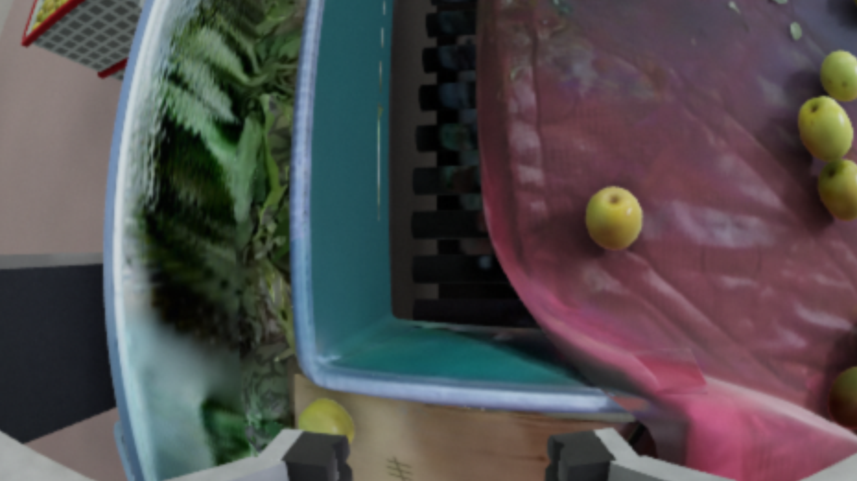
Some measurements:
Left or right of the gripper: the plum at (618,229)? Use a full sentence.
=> The lateral correction needed for the plum at (618,229) is to the right.
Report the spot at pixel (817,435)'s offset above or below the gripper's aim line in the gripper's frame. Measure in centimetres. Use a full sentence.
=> The up/down move of the end effector in its own frame that lines it up with the spot at pixel (817,435) is 2.7 cm down.
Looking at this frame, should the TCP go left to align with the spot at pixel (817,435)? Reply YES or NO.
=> NO
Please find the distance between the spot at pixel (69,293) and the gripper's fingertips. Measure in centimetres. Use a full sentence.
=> From the end effector fingertips to the spot at pixel (69,293) it is 36.1 cm.
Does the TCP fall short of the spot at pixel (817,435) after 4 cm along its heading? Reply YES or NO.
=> NO
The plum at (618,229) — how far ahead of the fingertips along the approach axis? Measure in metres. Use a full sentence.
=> The along-axis distance from the fingertips to the plum at (618,229) works out to 0.089 m.
